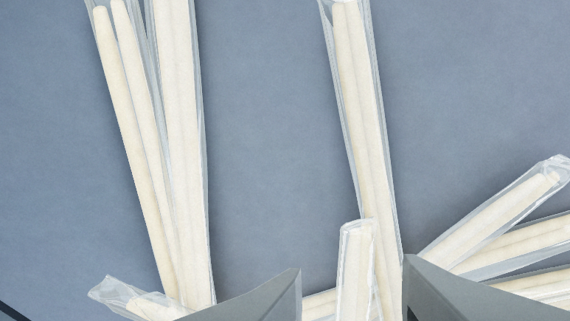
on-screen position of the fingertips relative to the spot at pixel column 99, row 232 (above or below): below
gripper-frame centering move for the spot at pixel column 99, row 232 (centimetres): left 10.3, down 4.0
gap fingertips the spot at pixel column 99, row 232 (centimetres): 15.4
